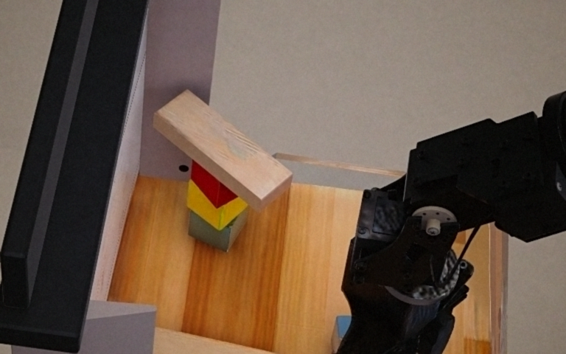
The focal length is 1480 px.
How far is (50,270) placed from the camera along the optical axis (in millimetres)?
525

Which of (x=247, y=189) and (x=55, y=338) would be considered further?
(x=247, y=189)

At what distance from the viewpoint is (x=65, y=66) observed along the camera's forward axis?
53.8 cm

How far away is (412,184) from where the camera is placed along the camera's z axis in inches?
26.97

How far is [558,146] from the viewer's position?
2.096 feet

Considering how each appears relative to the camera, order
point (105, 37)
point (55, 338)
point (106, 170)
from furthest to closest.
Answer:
point (105, 37)
point (106, 170)
point (55, 338)

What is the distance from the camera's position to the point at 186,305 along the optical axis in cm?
94.9

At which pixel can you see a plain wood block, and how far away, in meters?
[186, 119], 0.908 meters

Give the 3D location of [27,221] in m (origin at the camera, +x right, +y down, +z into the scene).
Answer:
(-0.086, 0.015, 0.496)

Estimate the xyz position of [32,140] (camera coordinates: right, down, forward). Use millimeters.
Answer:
(-87, -13, 517)

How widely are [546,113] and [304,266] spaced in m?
0.355

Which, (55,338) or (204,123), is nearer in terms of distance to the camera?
(55,338)

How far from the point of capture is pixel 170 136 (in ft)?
2.991

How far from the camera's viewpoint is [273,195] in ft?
2.916

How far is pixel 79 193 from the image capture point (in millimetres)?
546

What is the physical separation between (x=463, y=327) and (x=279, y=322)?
12.0cm

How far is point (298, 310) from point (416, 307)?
210mm

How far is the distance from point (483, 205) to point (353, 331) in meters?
0.132
